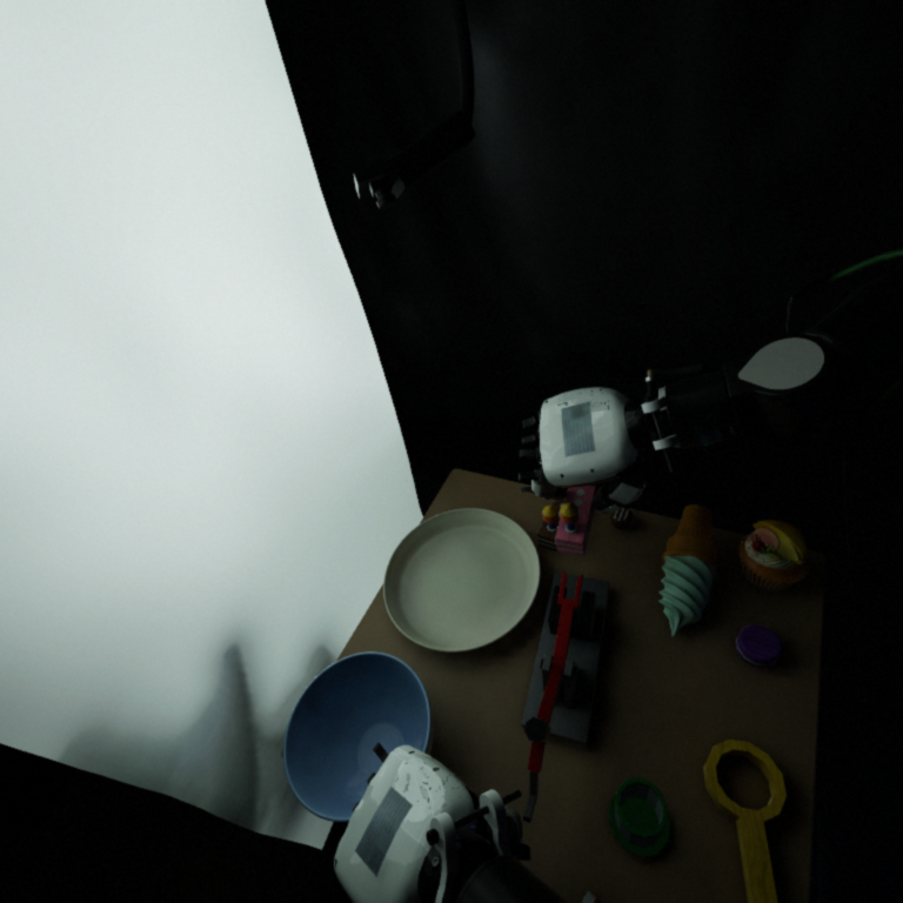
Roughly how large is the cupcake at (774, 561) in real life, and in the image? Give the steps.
Physical size ≈ 7.6 cm
Edges: (767, 519), (780, 590)
Size in the image = √((780 − 767)² + (590 − 519)²) = 72 px
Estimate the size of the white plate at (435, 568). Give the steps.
Physical size ≈ 19.8 cm
Edges: (405, 636), (517, 524)
Size in the image = √((517 − 405)² + (636 − 524)²) = 158 px
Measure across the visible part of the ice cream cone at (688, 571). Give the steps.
Physical size ≈ 14.1 cm
Edges: (683, 626), (695, 504)
Size in the image = √((695 − 683)² + (626 − 504)²) = 123 px
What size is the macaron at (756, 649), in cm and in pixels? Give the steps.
Physical size ≈ 4.1 cm
Edges: (749, 664), (768, 627)
Size in the image = √((768 − 749)² + (664 − 627)²) = 42 px
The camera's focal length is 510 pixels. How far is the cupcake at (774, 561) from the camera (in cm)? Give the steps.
Distance from the camera = focal length × physical size / size in the image = 510 × 7.6 / 72 = 53.8 cm
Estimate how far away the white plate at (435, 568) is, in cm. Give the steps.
Distance from the camera = focal length × physical size / size in the image = 510 × 19.8 / 158 = 63.9 cm
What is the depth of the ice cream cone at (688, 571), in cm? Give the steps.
Distance from the camera = focal length × physical size / size in the image = 510 × 14.1 / 123 = 58.5 cm
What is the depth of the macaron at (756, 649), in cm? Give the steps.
Distance from the camera = focal length × physical size / size in the image = 510 × 4.1 / 42 = 49.8 cm
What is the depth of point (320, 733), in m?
0.54
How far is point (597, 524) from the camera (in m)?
0.67
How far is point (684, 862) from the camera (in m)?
0.43
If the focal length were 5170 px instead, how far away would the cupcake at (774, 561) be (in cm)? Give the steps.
Distance from the camera = focal length × physical size / size in the image = 5170 × 7.6 / 72 = 545.7 cm
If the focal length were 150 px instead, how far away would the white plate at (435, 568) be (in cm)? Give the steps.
Distance from the camera = focal length × physical size / size in the image = 150 × 19.8 / 158 = 18.8 cm
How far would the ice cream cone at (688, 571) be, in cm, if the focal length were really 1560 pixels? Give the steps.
Distance from the camera = focal length × physical size / size in the image = 1560 × 14.1 / 123 = 178.8 cm
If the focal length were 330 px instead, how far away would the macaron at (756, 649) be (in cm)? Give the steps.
Distance from the camera = focal length × physical size / size in the image = 330 × 4.1 / 42 = 32.2 cm
